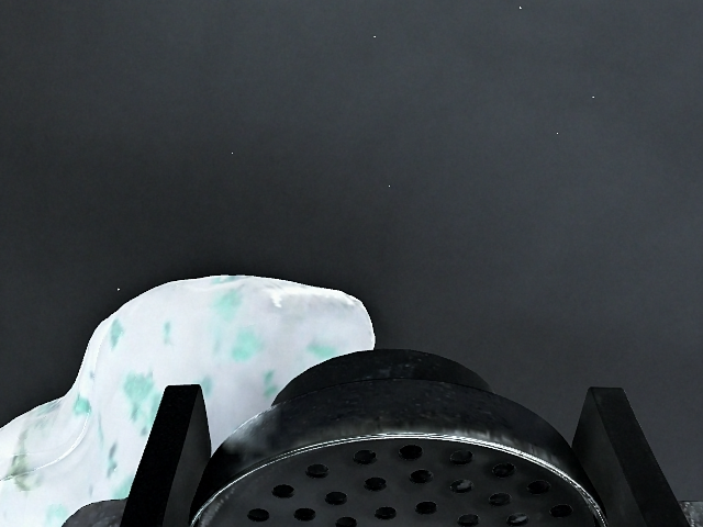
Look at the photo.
Camera-wise, point x=131, y=180 or point x=352, y=444, which is closer? point x=352, y=444
I wonder if point x=209, y=254 is further away from the camera than point x=610, y=14. yes
What's the depth of point x=417, y=437 in this frame? 4.3 inches
Would point x=200, y=145 be more than 10 inches from the camera in this shot? no
